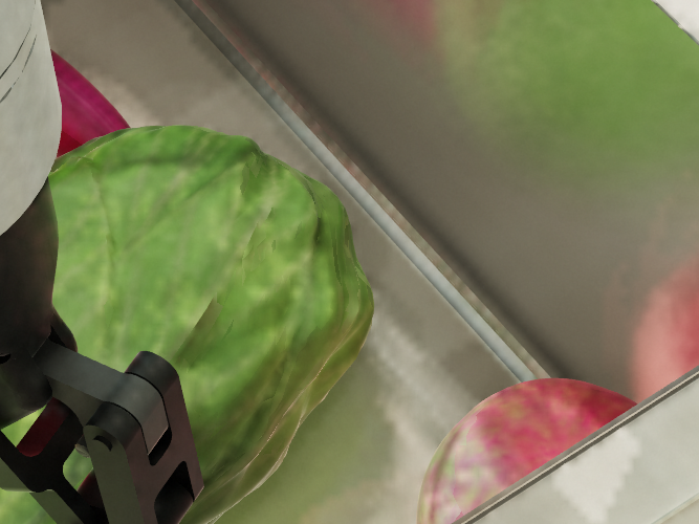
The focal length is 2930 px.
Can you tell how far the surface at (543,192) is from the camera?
about 0.829 m
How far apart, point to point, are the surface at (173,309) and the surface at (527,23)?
about 0.128 m
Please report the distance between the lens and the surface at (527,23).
about 0.783 m
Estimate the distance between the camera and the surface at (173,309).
about 0.818 m
